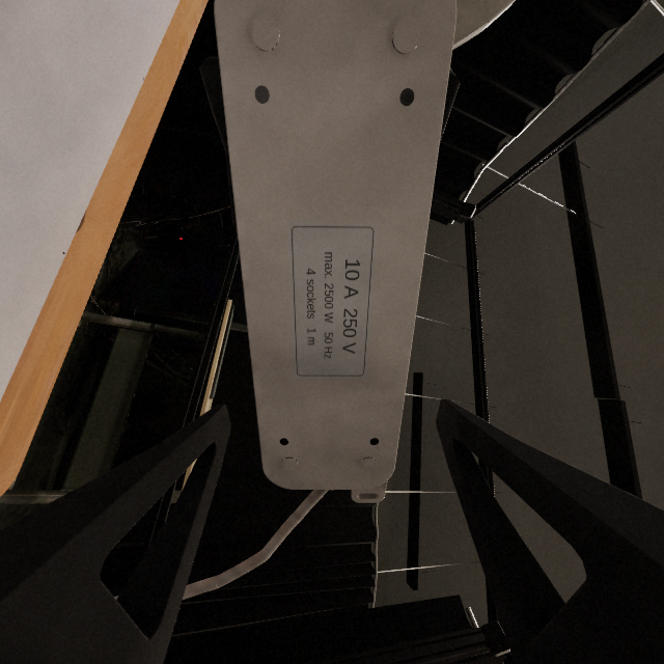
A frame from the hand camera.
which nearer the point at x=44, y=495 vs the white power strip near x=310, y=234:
the white power strip near x=310, y=234
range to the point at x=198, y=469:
9.7 centimeters
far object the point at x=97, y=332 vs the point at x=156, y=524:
the point at x=97, y=332
